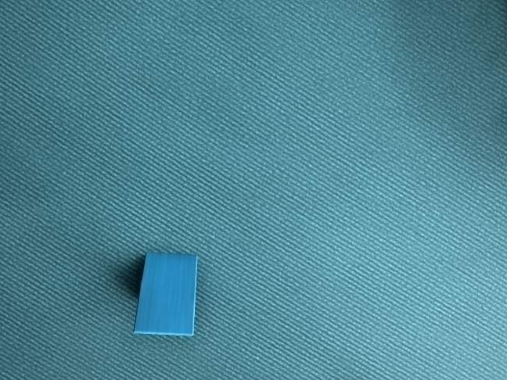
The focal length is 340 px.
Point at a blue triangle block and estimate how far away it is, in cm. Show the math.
Pixel: (174, 282)
Edge pixels: (163, 334), (167, 253)
Size in pixels = √((167 - 163)² + (334 - 253)²) = 81 px
Actual size ≈ 3.8 cm
Depth = focal length × actual size / size in pixels = 340 × 3.8 / 81 = 16.0 cm
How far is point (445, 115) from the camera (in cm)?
18.0
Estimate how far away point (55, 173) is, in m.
0.179
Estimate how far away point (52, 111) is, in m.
0.178
